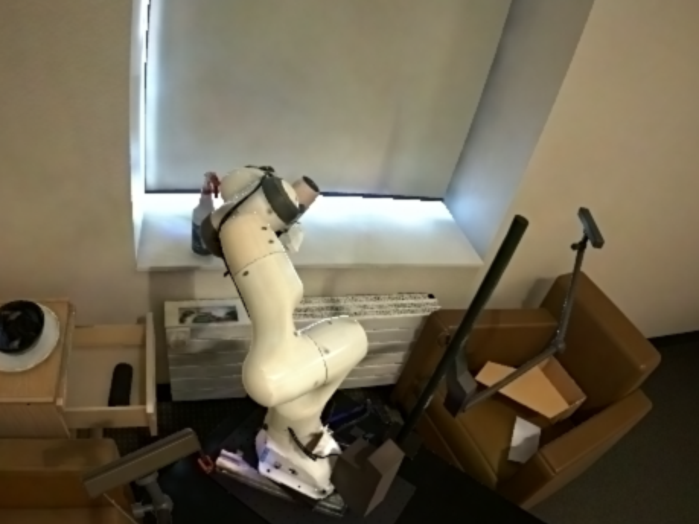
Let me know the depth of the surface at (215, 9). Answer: 4.6 ft
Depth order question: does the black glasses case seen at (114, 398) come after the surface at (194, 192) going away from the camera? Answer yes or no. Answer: No
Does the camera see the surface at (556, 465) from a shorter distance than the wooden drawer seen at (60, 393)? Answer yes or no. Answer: No
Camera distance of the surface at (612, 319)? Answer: 5.6 ft
